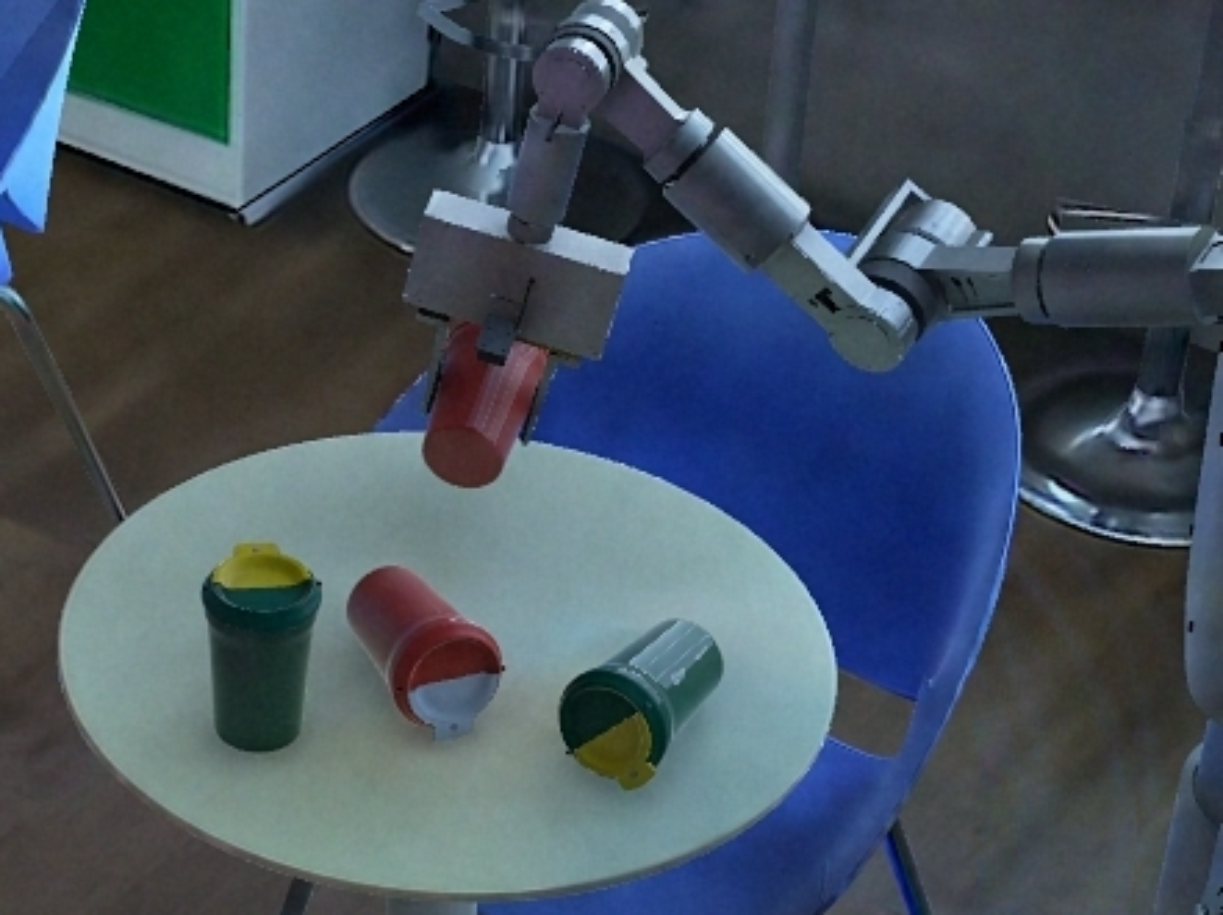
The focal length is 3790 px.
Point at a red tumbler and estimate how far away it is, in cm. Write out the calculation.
Location: (378, 594)
Endpoints: (362, 645), (429, 585)
Apparent size = sqrt((429 - 362)^2 + (645 - 585)^2) = 90 px
Physical size ≈ 6.9 cm
Distance from the camera = focal length * physical size / apparent size = 3790 * 6.9 / 90 = 290.6 cm
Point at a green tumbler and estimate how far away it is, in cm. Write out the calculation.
Location: (264, 664)
Endpoints: (210, 679), (307, 684)
Apparent size = sqrt((307 - 210)^2 + (684 - 679)^2) = 97 px
Physical size ≈ 7.2 cm
Distance from the camera = focal length * physical size / apparent size = 3790 * 7.2 / 97 = 281.3 cm
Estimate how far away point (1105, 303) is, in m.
2.84
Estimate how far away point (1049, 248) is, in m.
2.87
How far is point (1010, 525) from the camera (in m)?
3.06
